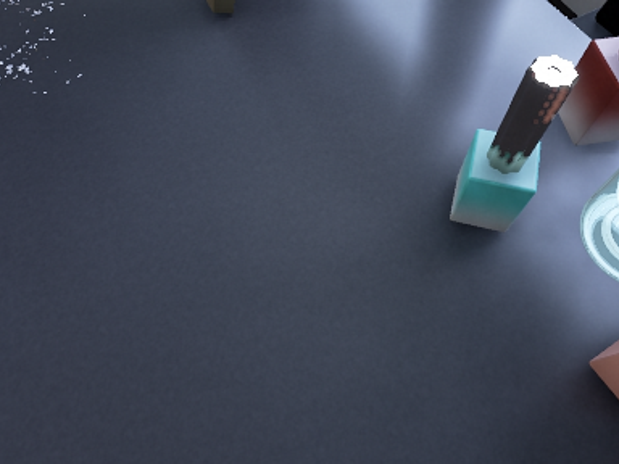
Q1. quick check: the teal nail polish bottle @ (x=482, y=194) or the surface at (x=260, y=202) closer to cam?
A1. the teal nail polish bottle @ (x=482, y=194)

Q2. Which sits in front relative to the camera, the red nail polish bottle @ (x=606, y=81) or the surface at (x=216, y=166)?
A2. the red nail polish bottle @ (x=606, y=81)

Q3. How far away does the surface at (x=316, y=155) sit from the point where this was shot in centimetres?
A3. 21.5 cm

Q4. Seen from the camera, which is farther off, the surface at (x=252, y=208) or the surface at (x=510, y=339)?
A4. the surface at (x=252, y=208)

